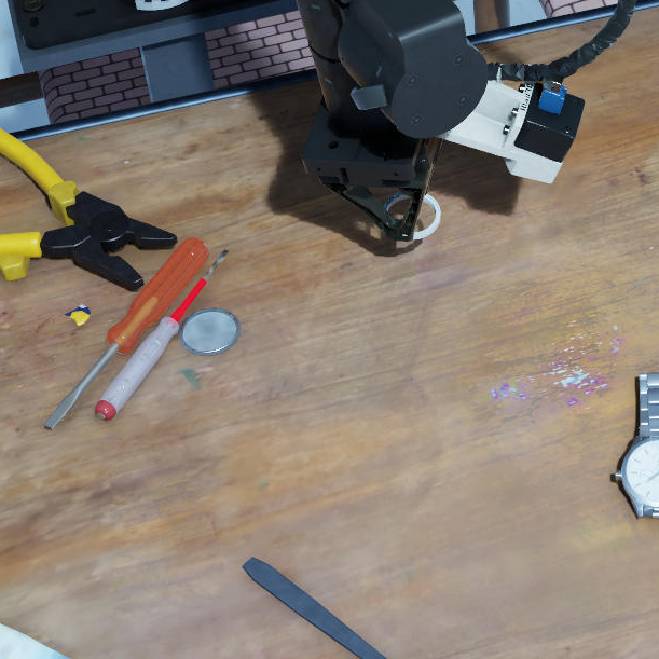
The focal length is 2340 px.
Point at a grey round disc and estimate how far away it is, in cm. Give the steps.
Pixel: (213, 340)
Edges: (179, 331), (240, 331)
Apparent size = 240 - 179 = 61 px
Actual size ≈ 3.7 cm
Depth = focal length * actual size / apparent size = 2340 * 3.7 / 61 = 141.9 cm
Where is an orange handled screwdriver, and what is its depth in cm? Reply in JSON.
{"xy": [186, 257], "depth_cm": 143.3}
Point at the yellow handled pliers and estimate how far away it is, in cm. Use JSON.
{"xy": [83, 221], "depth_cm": 146.6}
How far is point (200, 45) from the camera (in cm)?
162.9
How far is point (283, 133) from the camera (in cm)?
152.7
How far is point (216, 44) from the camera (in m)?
2.183
